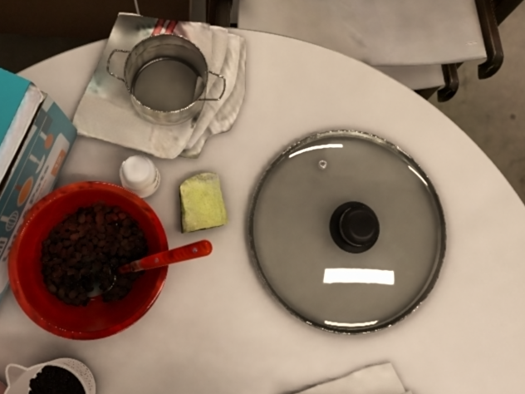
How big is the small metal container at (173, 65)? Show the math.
Real size ≈ 10.4 cm
Endpoints: (140, 41), (196, 113)
Apparent size = sqrt((196 - 140)^2 + (113 - 41)^2) = 91 px
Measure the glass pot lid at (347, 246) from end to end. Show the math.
Real size ≈ 24.4 cm
Endpoints: (347, 129), (347, 334)
Apparent size = 334 - 129 = 205 px
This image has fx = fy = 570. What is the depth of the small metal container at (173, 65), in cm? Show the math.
Depth = focal length * real size / apparent size = 570 * 10.4 / 91 = 65.1 cm
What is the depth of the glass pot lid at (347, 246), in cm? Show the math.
Depth = focal length * real size / apparent size = 570 * 24.4 / 205 = 67.8 cm
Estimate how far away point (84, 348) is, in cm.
63.3
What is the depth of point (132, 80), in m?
0.691
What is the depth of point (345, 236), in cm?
64.1
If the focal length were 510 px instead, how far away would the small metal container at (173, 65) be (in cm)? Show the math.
Depth = focal length * real size / apparent size = 510 * 10.4 / 91 = 58.3 cm
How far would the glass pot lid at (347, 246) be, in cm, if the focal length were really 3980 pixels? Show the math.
Depth = focal length * real size / apparent size = 3980 * 24.4 / 205 = 473.7 cm
